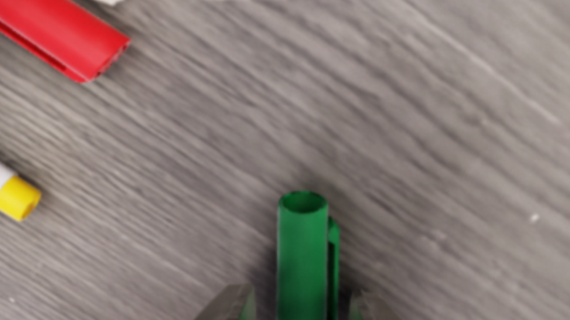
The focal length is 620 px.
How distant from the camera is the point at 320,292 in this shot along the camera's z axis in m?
0.14

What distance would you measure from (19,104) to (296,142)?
2.62 inches

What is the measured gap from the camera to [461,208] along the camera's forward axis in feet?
0.44

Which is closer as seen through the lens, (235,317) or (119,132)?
(235,317)

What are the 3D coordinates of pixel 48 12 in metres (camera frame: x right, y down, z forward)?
(-0.047, -0.029, 0.122)

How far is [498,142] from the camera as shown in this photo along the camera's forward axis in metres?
0.13

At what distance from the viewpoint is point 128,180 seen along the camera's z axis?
0.15 meters

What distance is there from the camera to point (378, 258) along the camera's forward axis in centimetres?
14.4

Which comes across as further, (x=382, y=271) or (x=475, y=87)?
(x=382, y=271)

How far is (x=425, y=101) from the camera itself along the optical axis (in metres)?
0.13

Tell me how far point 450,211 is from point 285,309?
1.71 inches

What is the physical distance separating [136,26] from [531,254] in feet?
0.32

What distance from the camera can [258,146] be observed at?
13.8 centimetres

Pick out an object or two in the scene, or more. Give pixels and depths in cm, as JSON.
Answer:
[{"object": "white pen", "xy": [23, 198], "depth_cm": 14.8}, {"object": "red pen cap", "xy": [65, 48], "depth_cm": 12.3}]

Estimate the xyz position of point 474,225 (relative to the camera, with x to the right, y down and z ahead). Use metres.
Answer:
(0.042, 0.014, 0.136)

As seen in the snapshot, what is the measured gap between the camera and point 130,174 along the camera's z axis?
14.8 cm

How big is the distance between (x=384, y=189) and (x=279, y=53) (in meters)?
0.04
